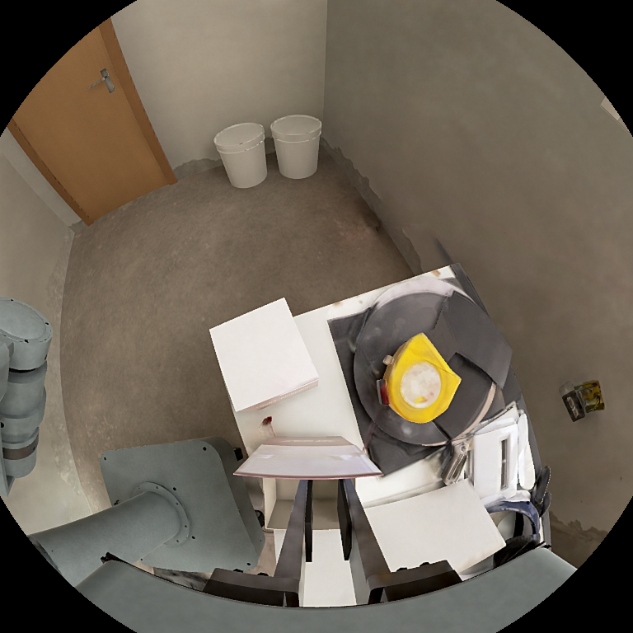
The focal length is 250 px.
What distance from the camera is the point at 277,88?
1.12 metres

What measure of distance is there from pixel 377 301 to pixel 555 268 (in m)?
0.63

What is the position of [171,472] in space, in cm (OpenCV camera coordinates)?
(-47.0, 50.5, 60.5)

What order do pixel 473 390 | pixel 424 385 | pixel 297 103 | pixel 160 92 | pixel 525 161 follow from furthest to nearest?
pixel 297 103 > pixel 160 92 > pixel 525 161 > pixel 473 390 > pixel 424 385

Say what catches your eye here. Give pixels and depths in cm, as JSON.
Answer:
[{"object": "white cover plates", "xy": [488, 466], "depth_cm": 25.1}, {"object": "sandpaper sheet", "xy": [471, 340], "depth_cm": 30.7}, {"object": "blue headgear", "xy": [497, 504], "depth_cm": 22.3}, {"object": "pink box", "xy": [270, 341], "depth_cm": 23.4}, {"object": "flat plastic plate", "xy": [508, 414], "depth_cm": 28.4}, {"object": "yellow tape measure", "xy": [405, 388], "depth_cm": 25.5}]

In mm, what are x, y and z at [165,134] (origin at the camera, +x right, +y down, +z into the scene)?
(-1008, -1212, 1145)

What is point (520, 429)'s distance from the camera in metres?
0.27

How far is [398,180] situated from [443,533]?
49.87 inches

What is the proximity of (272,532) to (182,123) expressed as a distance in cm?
233.7

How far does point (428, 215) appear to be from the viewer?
0.96 meters

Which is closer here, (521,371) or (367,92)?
(521,371)

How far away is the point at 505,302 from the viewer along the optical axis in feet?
2.38

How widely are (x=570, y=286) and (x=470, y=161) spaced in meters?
0.51

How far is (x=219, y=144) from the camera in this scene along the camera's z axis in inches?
44.53

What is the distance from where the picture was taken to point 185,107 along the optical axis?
3.379ft

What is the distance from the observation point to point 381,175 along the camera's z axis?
114.9cm

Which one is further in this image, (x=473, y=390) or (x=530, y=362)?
(x=530, y=362)

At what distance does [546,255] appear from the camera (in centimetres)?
49.4
